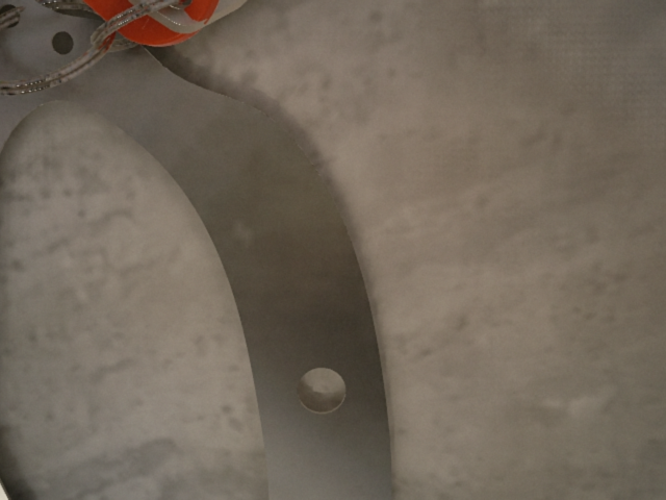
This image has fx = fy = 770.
Q: What distance separates pixel x=73, y=122 from the camera?
A: 5 inches.
Q: Pixel x=73, y=122 from pixel x=624, y=224, distance?
A: 4 inches.
Q: From the camera, how far is pixel x=603, y=108?
A: 5 inches.
